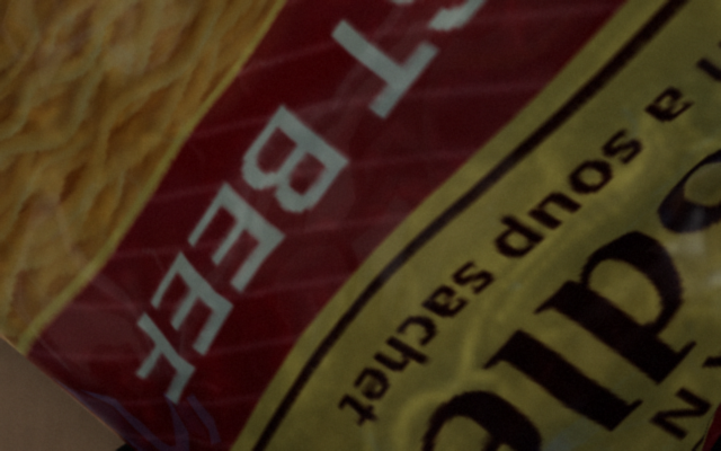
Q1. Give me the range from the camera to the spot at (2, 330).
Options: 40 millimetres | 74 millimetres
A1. 74 millimetres

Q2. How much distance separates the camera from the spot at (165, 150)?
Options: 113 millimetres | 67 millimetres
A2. 67 millimetres

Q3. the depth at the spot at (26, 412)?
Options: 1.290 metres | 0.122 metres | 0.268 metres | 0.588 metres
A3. 0.122 metres

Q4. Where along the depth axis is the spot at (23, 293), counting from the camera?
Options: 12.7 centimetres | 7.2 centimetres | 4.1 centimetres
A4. 7.2 centimetres

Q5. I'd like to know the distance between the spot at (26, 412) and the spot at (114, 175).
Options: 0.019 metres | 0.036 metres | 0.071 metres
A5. 0.071 metres

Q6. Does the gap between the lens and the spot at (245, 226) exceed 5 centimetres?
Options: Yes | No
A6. Yes

